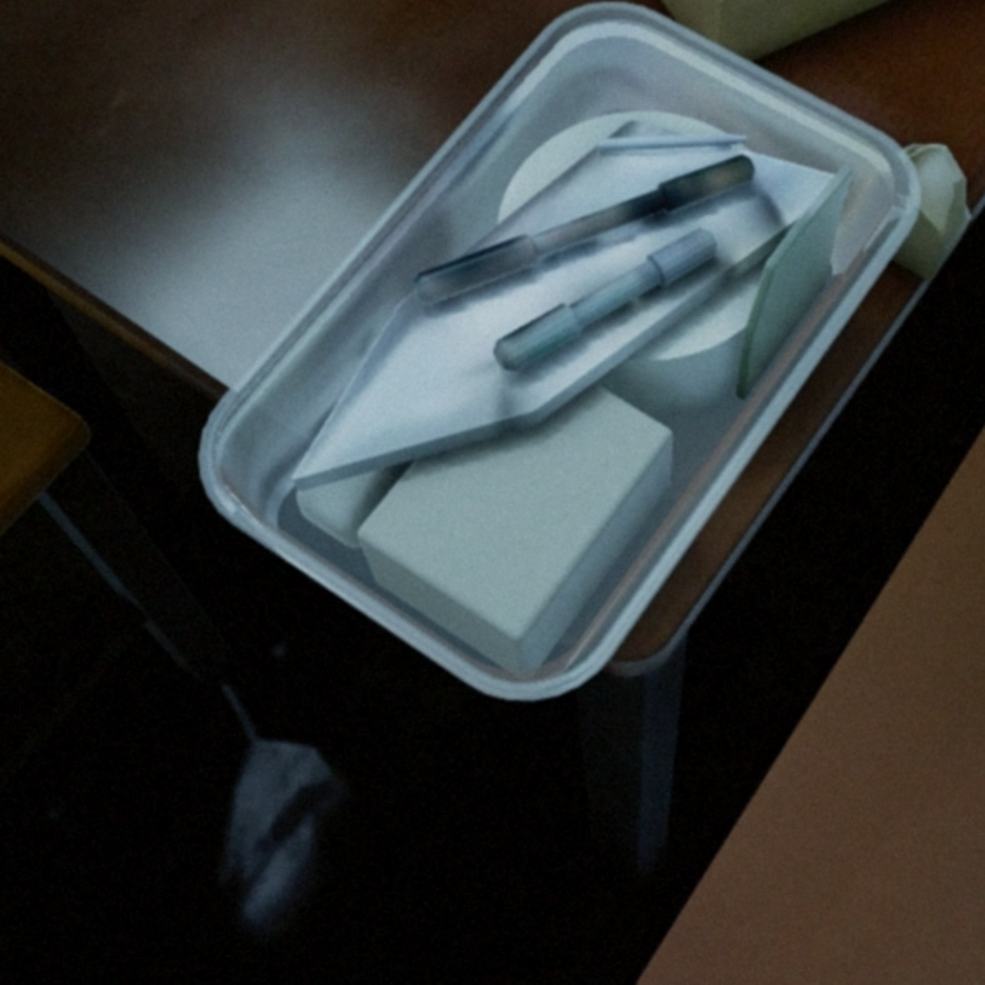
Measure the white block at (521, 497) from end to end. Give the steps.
True size: about 10.1 cm
Edge pixels: (433, 620), (601, 387)
Apparent size = sqrt((601 - 433)^2 + (620 - 387)^2) = 287 px
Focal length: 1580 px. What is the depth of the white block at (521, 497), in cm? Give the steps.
Depth = focal length * true size / apparent size = 1580 * 10.1 / 287 = 55.6 cm
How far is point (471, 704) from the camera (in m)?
1.324
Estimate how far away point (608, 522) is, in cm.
54.7
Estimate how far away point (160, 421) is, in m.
1.433
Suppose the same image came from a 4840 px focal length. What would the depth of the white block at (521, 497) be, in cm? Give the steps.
Depth = focal length * true size / apparent size = 4840 * 10.1 / 287 = 170.3 cm
